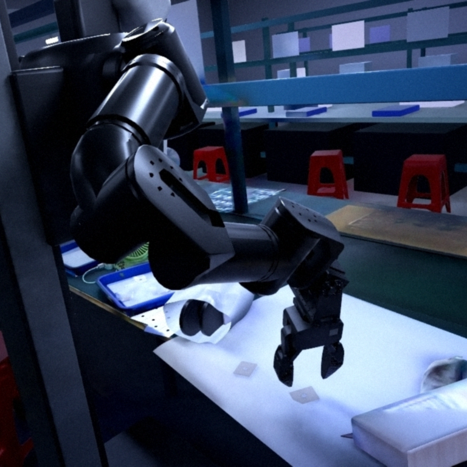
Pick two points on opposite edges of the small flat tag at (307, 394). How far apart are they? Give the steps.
Actual span ≈ 4.6 cm
Edge pixels: (292, 399), (316, 392)
Span in the image = √((316 - 292)² + (399 - 392)²) = 25 px
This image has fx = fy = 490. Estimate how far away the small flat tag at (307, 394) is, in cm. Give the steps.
Depth = focal length × actual span / span in the image = 490 × 4.6 / 25 = 90.2 cm
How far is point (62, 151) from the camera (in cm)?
78.5
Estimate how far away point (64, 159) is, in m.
0.789
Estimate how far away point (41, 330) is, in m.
0.830
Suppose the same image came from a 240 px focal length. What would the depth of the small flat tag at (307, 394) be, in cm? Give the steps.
Depth = focal length × actual span / span in the image = 240 × 4.6 / 25 = 44.2 cm
